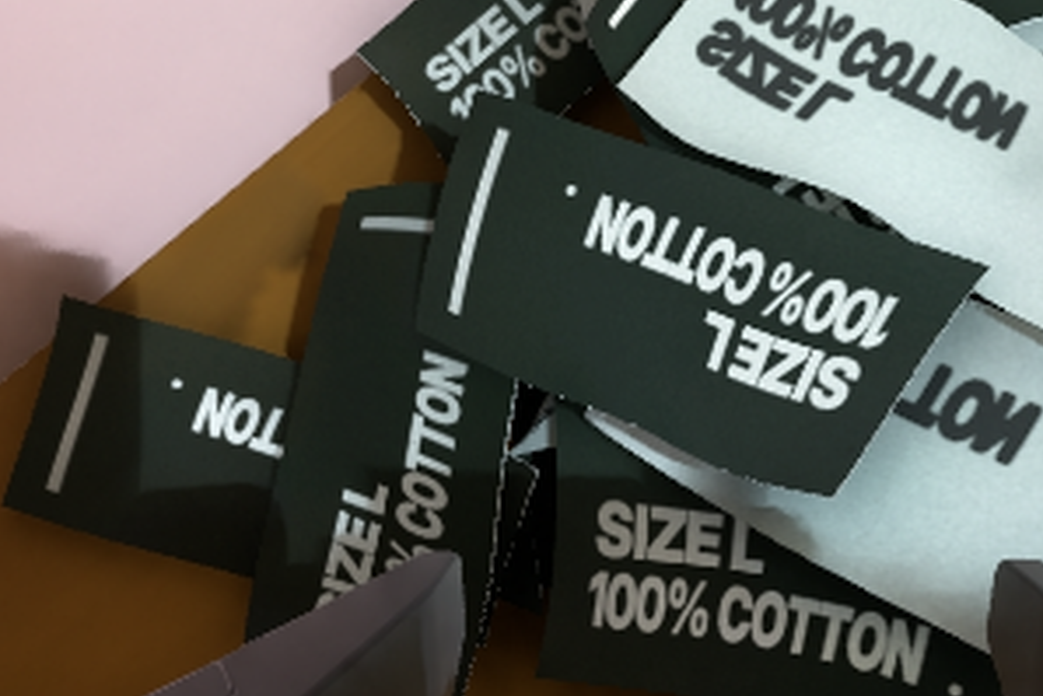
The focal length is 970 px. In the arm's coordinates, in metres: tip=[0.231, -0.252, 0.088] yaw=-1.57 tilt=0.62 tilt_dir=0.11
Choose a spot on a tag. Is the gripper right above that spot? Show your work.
Tag: at (187, 438)
Spot straight below the gripper: (722, 632)
Offset right in the image ≈ -0.102 m
Offset up in the image ≈ 0.037 m
Image right, in the arm's axes = (cos(yaw), sin(yaw)) = (cos(-1.57), sin(-1.57)) = (0.001, -1.000)
Image up, in the arm's axes = (-sin(yaw), cos(yaw)) = (1.000, 0.001)
Move = offset right × image right + offset up × image up = -0.102 × (0.001, -1.000) + 0.037 × (1.000, 0.001) = (0.037, 0.102) m
New position = tip + move = (0.231, -0.252) + (0.037, 0.102) = (0.268, -0.150) m
Distance to move = √(0.037² + 0.102²) = 0.109 m
Lined up (within 0.02 m)? 0.109 ≥ 0.02, so no
